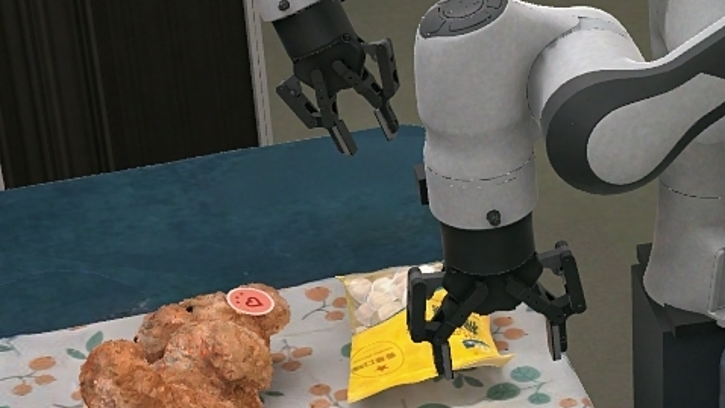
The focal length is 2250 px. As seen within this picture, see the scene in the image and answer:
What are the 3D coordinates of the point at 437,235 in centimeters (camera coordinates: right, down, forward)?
(8.8, 3.7, 265.4)

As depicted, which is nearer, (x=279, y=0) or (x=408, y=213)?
(x=279, y=0)

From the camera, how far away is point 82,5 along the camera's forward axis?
333.1 centimetres

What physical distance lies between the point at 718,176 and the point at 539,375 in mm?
281

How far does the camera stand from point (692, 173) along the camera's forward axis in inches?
93.80

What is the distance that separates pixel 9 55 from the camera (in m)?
3.270

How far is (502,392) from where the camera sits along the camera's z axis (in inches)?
93.37

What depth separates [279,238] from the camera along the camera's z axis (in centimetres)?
267.4

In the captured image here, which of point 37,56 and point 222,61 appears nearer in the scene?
point 37,56

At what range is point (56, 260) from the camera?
2.669m

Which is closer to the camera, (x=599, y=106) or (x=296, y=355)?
(x=599, y=106)

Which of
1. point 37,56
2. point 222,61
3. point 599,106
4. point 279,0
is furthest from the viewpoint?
point 222,61

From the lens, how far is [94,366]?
210.6cm

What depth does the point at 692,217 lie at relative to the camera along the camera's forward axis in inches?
94.85

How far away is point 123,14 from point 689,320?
1.261 metres

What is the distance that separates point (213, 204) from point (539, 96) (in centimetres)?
108.2

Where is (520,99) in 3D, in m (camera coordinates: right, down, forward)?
(0.123, -0.081, 1.748)

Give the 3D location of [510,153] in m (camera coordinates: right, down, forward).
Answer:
(0.115, -0.039, 1.762)

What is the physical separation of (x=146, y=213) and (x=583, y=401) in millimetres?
664

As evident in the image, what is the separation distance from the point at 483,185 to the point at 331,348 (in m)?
0.732

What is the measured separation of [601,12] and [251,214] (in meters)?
1.017

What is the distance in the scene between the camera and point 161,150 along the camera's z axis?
139.32 inches

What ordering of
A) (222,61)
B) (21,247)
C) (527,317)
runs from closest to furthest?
(527,317) < (21,247) < (222,61)
